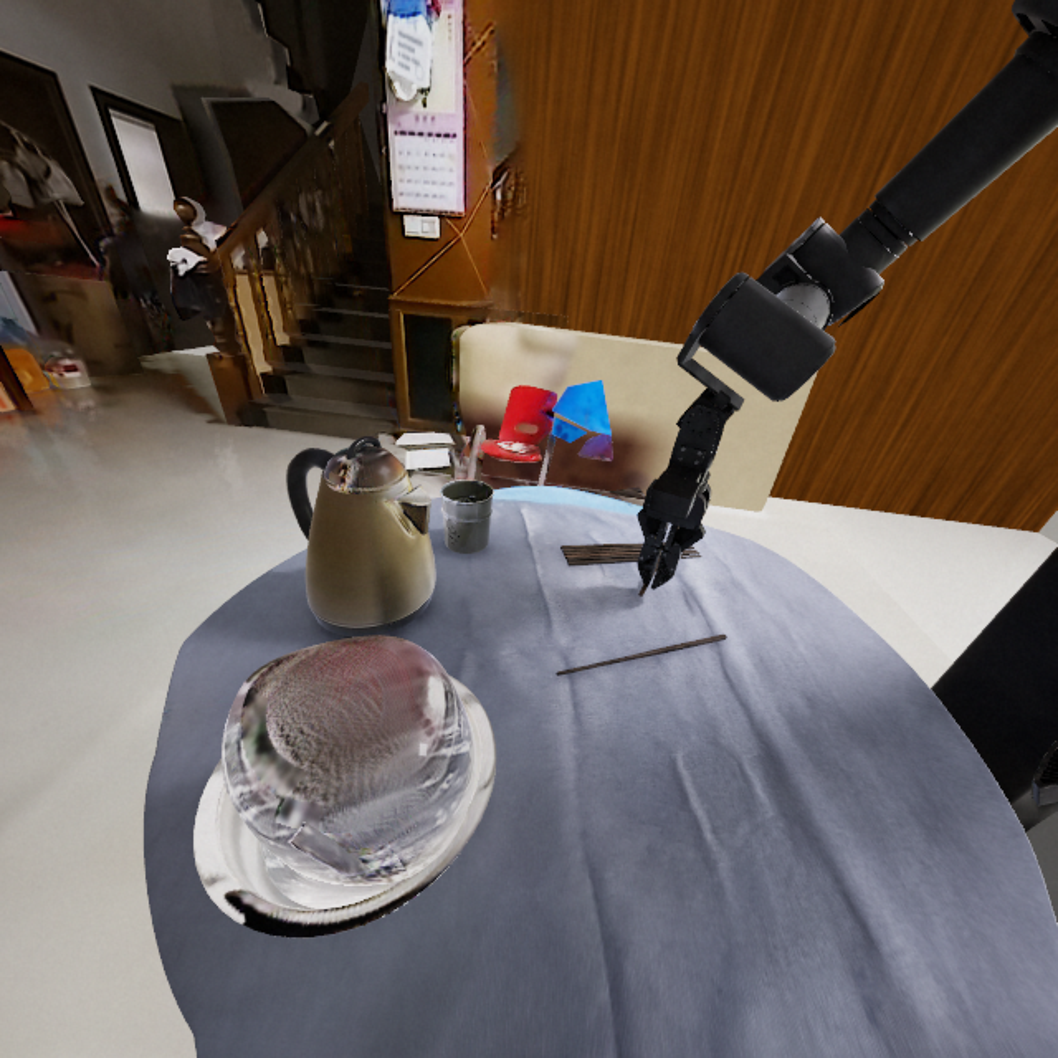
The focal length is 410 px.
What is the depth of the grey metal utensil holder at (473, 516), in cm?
70.9
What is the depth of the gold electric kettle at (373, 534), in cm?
47.4
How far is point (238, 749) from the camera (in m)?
0.242
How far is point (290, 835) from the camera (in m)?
0.213
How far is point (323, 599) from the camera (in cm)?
48.6
